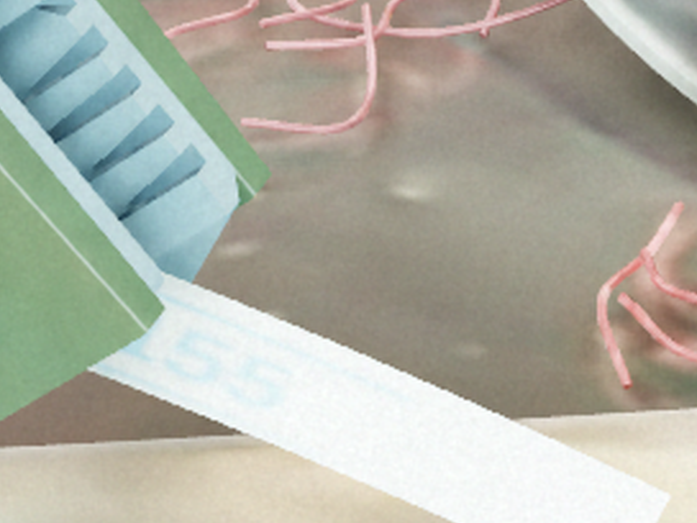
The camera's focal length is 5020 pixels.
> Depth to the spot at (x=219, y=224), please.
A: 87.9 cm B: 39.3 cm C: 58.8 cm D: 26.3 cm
B
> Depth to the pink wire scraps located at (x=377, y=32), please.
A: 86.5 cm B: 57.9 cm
B
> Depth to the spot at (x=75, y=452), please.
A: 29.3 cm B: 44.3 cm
B
